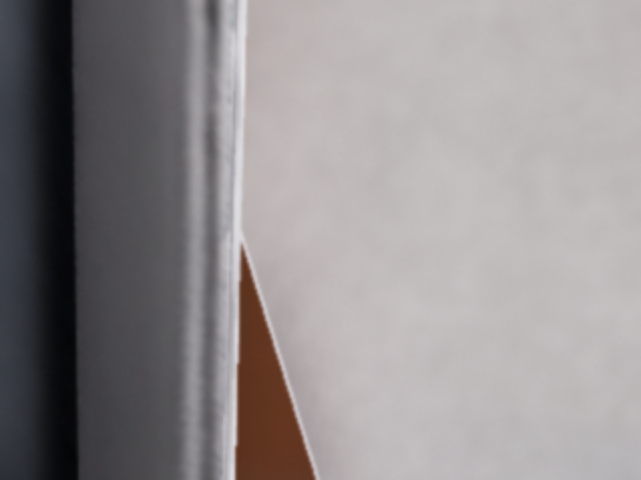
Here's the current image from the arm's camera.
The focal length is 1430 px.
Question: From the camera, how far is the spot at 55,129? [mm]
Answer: 194 mm

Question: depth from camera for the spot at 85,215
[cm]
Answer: 18.6 cm

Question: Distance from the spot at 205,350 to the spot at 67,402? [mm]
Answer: 26 mm

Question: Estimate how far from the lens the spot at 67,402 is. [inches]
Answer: 8.1 in

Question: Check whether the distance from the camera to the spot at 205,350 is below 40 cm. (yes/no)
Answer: Yes

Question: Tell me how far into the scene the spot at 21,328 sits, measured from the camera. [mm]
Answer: 201 mm

